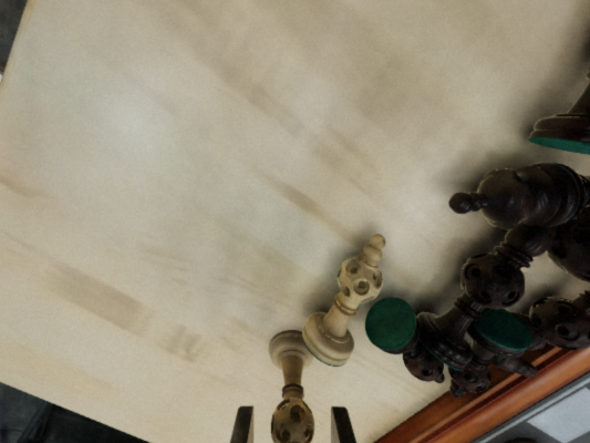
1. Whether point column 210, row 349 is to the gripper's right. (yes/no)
No
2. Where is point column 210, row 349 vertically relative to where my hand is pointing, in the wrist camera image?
Up 0.2 inches
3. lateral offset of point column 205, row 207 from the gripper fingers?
Left 1.7 inches
